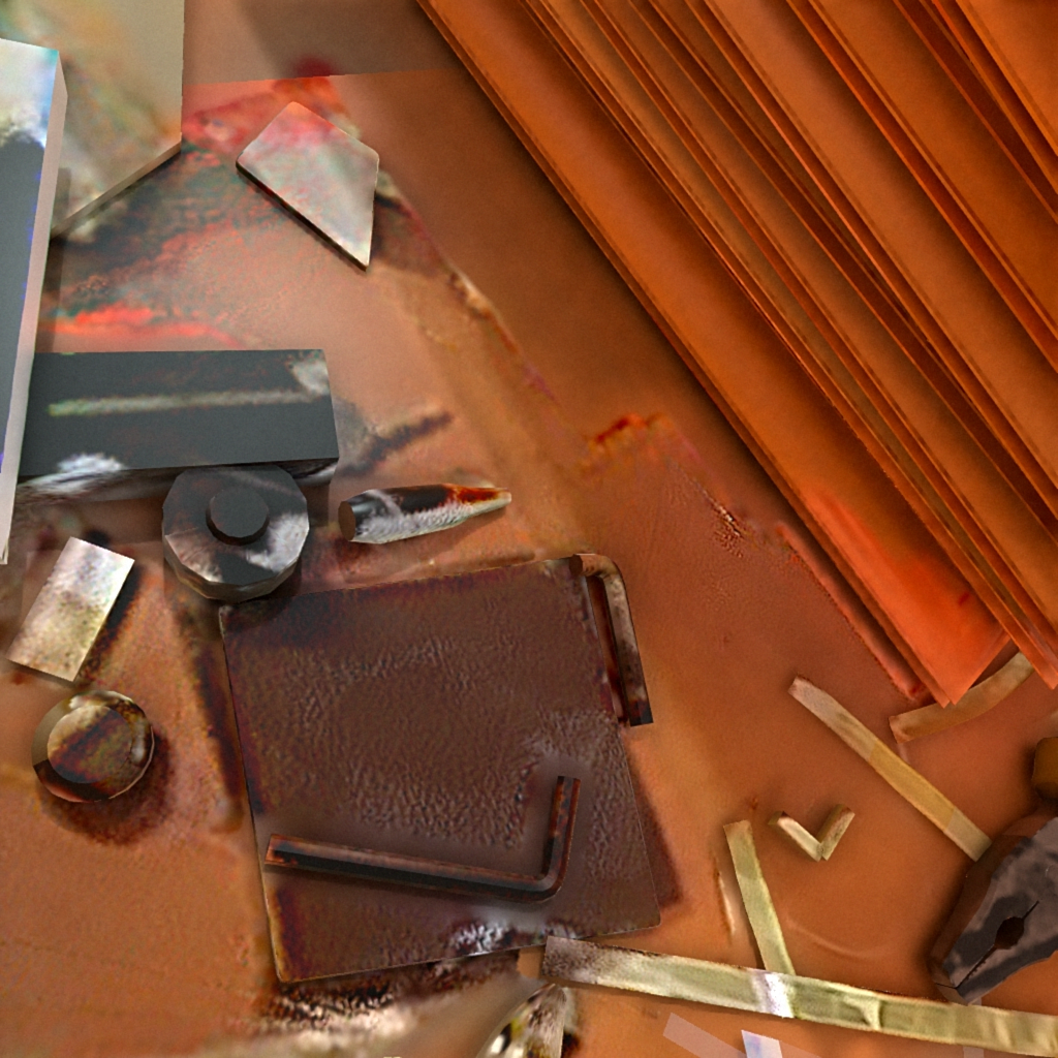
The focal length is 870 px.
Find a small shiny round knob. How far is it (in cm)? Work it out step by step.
Position in the image: (120, 740)
Endpoints: (67, 697), (116, 795)
Apparent size = √((116 − 67)² + (795 − 697)²) = 110 px
Physical size ≈ 2.3 cm
Distance = focal length × physical size / apparent size = 870 × 2.3 / 110 = 18.2 cm
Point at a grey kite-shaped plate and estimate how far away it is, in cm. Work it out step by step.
Position in the image: (331, 160)
Endpoints: (265, 128), (373, 215)
Apparent size = √((373 − 265)² + (215 − 128)²) = 139 px
Physical size ≈ 3.8 cm
Distance = focal length × physical size / apparent size = 870 × 3.8 / 139 = 23.8 cm
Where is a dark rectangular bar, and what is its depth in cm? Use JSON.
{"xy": [189, 415], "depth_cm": 19.5}
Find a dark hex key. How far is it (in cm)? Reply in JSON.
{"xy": [517, 883], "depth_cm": 20.1}
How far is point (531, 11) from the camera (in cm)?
25.9
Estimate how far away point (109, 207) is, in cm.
22.5
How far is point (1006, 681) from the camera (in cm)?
27.5
